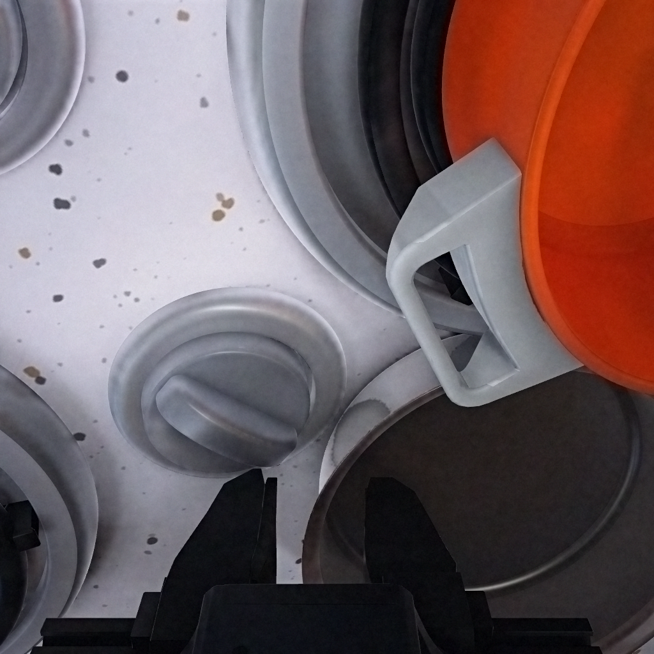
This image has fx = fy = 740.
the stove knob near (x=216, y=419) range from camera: 0.15 m.
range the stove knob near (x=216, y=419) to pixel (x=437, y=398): 0.06 m.
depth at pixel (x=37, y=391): 0.16 m.
